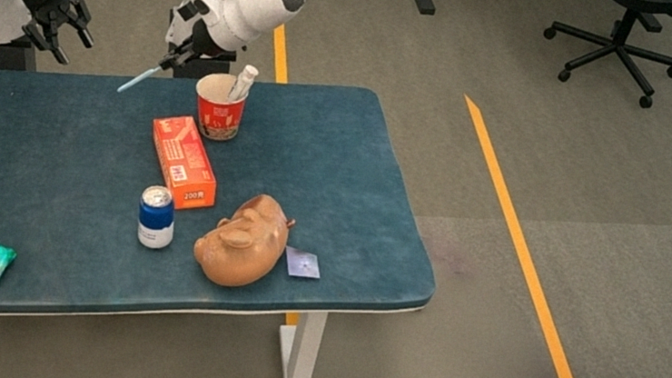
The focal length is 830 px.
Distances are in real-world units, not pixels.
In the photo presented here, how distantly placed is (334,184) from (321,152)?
0.359 feet

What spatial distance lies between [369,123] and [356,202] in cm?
28.7

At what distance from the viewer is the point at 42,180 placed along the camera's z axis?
165.1 cm

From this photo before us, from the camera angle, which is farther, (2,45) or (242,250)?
(2,45)

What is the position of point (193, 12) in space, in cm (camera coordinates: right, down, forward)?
(-24.9, -31.0, 143.6)

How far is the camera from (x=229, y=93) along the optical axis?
1.802 m

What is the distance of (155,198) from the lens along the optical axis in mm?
1514

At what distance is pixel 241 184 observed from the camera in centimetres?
174.7

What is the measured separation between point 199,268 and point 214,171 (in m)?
0.281

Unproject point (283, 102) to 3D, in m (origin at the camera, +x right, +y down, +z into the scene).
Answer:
(-0.126, -0.209, 1.987)

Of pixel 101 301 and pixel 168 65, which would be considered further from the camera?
pixel 168 65

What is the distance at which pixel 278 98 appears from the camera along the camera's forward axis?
78.52 inches

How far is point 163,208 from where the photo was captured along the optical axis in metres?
1.506

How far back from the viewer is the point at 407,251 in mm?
1686

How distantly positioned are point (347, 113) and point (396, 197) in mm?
300

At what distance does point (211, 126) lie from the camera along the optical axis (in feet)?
5.941

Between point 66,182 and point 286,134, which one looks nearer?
point 66,182
